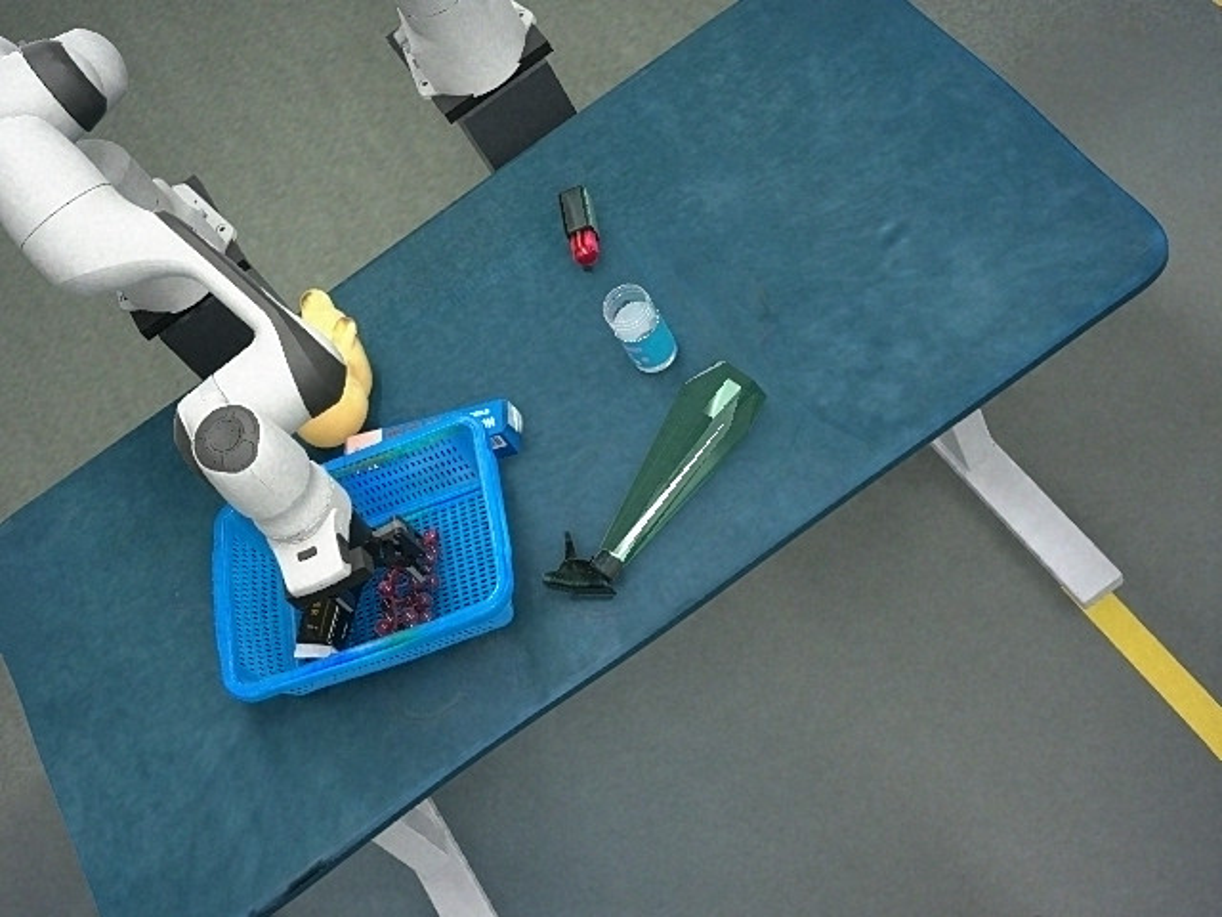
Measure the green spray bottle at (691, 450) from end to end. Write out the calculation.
Physical size ≈ 24.6 cm
Edges: (626, 565), (738, 369)
Apparent size = √((738 - 626)² + (565 - 369)²) = 226 px
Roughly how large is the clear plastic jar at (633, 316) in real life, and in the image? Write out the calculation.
Physical size ≈ 11.3 cm
Edges: (615, 288), (665, 368)
Apparent size = √((665 - 615)² + (368 - 288)²) = 94 px
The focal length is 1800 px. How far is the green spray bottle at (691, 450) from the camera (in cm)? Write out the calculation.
Distance from the camera = focal length · physical size / apparent size = 1800 · 24.6 / 226 = 195.9 cm
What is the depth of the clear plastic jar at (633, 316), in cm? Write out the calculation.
Distance from the camera = focal length · physical size / apparent size = 1800 · 11.3 / 94 = 216.4 cm
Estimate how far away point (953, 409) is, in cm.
192.9
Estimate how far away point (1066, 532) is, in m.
2.577
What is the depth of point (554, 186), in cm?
230.0
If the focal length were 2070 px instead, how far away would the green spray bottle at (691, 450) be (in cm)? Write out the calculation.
Distance from the camera = focal length · physical size / apparent size = 2070 · 24.6 / 226 = 225.3 cm
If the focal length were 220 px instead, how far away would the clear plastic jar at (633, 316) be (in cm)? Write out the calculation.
Distance from the camera = focal length · physical size / apparent size = 220 · 11.3 / 94 = 26.4 cm
